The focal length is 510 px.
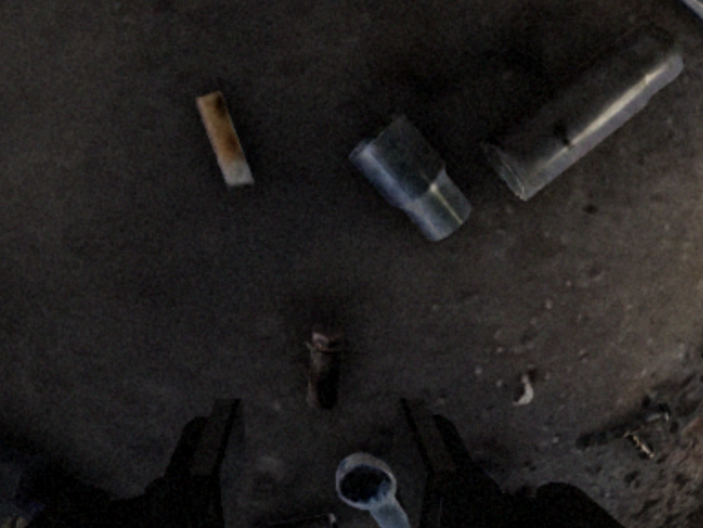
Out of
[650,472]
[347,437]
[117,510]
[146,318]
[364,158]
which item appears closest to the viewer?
[117,510]

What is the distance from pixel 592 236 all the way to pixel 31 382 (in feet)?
0.742

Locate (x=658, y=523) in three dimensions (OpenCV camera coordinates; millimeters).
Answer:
(183, 143, 230)

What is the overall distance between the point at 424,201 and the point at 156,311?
0.325 ft

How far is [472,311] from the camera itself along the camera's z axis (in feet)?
0.581

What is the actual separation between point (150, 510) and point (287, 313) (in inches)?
3.84

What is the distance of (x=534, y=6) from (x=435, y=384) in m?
0.139

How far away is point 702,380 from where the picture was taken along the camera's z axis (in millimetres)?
198

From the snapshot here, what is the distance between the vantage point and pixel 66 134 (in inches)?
5.75

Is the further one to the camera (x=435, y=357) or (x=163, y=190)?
(x=435, y=357)

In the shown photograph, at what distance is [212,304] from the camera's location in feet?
0.555

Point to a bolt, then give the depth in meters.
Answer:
(320, 393), 0.171 meters

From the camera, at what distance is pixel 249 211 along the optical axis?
0.160 meters

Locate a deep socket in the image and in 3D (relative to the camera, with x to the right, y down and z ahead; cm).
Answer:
(546, 139), at (5.6, -3.6, 13.6)

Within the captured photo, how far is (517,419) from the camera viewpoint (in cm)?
19.4

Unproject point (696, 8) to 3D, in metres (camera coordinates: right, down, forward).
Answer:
(0.123, -0.094, 0.137)

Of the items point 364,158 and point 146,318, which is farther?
point 146,318

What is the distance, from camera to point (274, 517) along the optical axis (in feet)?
0.669

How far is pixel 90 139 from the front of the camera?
14.8cm
